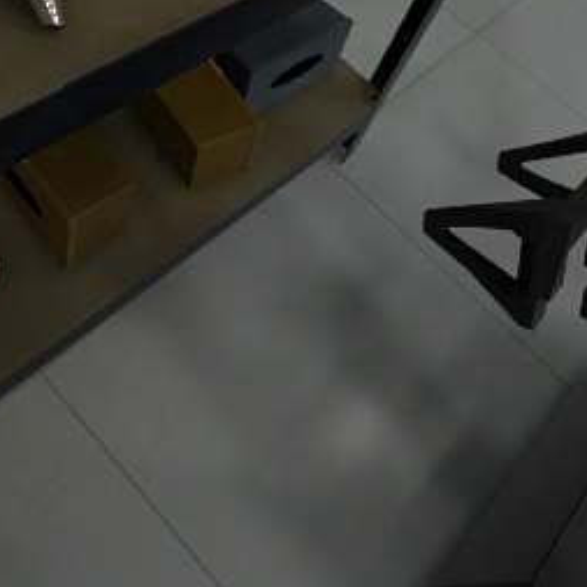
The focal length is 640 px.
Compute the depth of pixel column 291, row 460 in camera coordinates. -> 90.9 cm
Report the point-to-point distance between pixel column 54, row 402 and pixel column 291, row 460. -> 32.4 cm
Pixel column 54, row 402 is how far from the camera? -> 84.5 cm
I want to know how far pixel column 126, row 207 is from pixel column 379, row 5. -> 93.5 cm
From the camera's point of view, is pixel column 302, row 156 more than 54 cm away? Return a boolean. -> True
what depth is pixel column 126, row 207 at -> 73.5 cm
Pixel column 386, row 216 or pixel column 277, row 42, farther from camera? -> Pixel column 386, row 216
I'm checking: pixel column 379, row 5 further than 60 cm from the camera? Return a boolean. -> True
